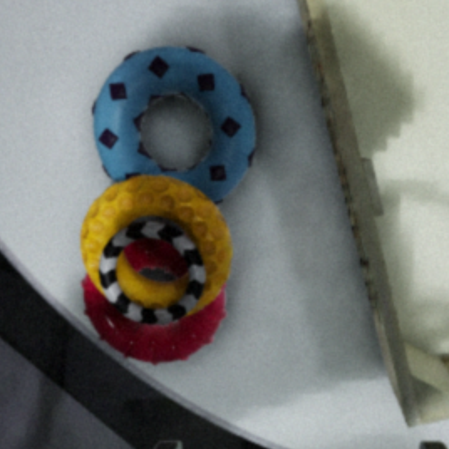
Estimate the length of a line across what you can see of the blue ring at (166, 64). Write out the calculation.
Real span: about 9.4 cm
Opposite edges: (93, 100), (254, 137)
Span in the image = sqrt((254 - 93)^2 + (137 - 100)^2) = 165 px
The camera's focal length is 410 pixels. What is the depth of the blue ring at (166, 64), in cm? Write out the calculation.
Distance from the camera = focal length * real span / span in the image = 410 * 9.4 / 165 = 23.4 cm
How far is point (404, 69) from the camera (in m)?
0.25
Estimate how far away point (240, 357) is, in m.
0.30
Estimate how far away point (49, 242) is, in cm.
28.4
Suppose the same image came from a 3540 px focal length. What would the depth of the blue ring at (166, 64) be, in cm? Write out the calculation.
Distance from the camera = focal length * real span / span in the image = 3540 * 9.4 / 165 = 201.7 cm
